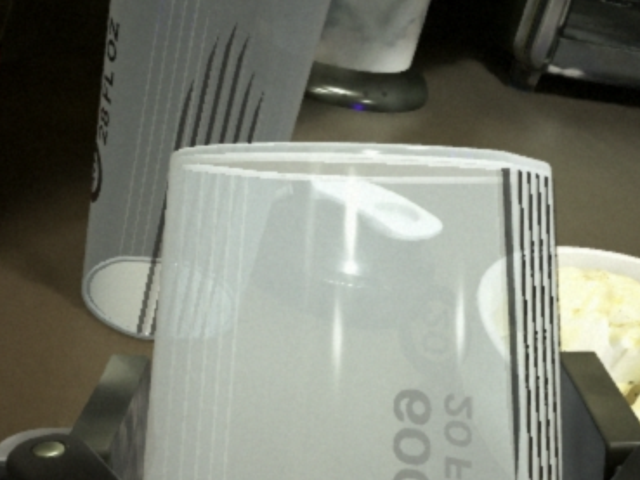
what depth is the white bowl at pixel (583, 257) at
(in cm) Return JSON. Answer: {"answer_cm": 43.4}
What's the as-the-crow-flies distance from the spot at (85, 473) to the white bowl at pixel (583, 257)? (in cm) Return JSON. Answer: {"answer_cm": 33.2}
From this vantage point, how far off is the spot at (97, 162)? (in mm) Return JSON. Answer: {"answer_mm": 396}
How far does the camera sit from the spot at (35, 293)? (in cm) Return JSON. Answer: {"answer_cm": 42.6}
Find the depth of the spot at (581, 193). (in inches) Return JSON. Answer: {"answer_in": 27.9}
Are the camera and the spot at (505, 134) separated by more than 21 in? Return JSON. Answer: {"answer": true}
